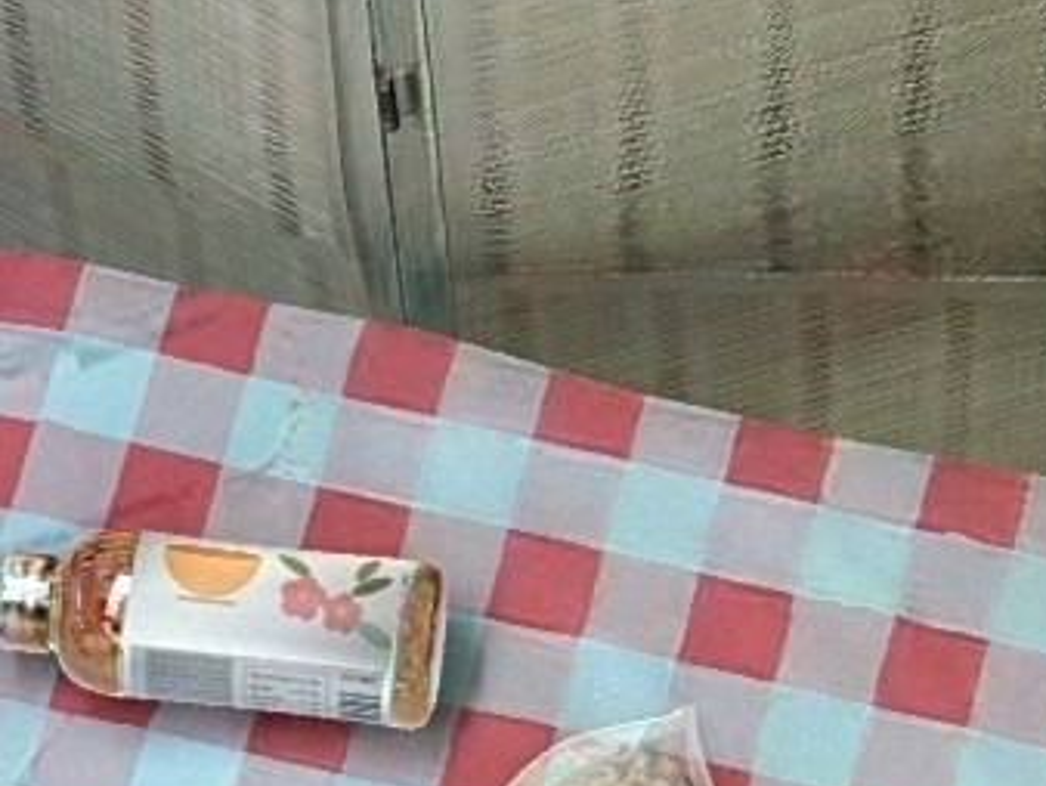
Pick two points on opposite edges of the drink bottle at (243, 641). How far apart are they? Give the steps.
Real size ≈ 6.3 cm
Endpoints: (237, 705), (254, 545)
Size in the image = √((254 − 237)² + (705 − 545)²) = 161 px
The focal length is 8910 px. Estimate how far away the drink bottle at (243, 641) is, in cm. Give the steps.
Depth = focal length × real size ÷ size in the image = 8910 × 6.3 ÷ 161 = 348.7 cm
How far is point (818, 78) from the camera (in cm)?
363.1
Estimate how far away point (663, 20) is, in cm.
353.7
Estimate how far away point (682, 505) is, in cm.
356.6
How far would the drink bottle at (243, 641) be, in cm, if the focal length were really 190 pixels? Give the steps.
Depth = focal length × real size ÷ size in the image = 190 × 6.3 ÷ 161 = 7.4 cm
